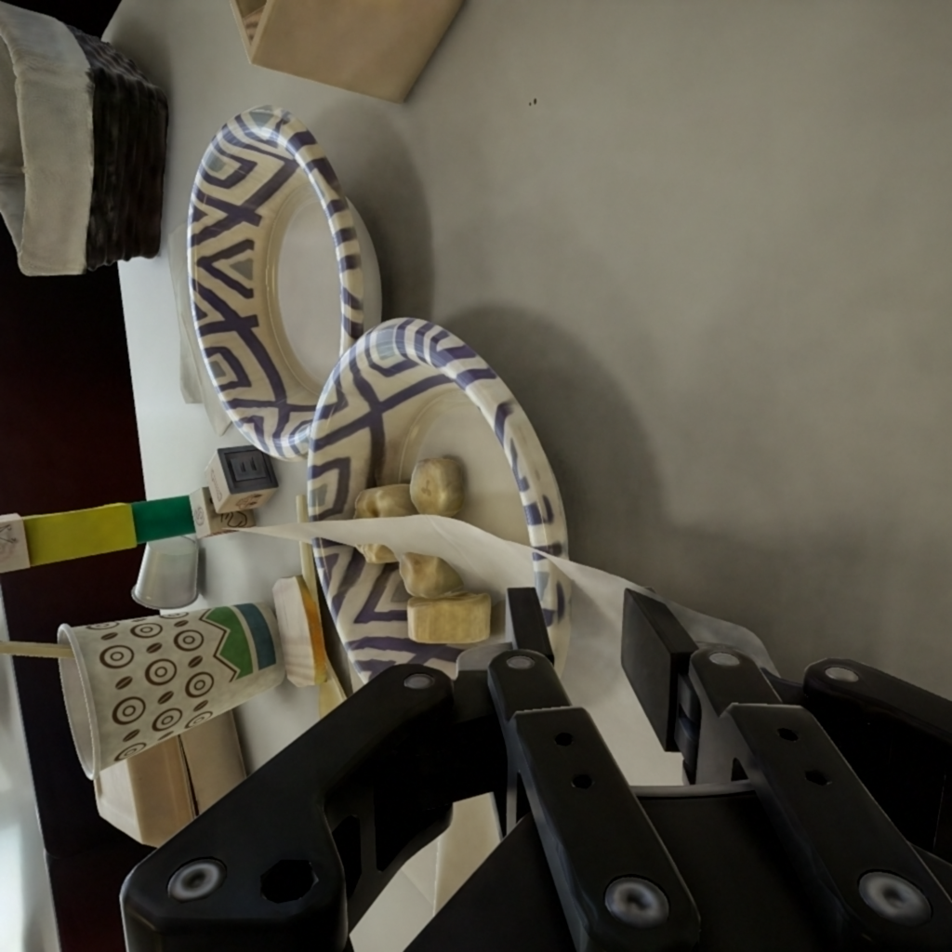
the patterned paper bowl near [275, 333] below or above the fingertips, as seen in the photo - Above.
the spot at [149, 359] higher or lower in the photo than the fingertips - Higher.
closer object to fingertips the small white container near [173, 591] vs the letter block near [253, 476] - The letter block.
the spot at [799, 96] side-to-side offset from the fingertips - 50 mm to the right.
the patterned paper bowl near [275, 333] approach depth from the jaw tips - 215 mm.
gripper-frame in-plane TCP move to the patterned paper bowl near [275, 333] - 125 mm to the left and 72 mm up.
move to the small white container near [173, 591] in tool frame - 250 mm to the left, 125 mm down and 346 mm forward.
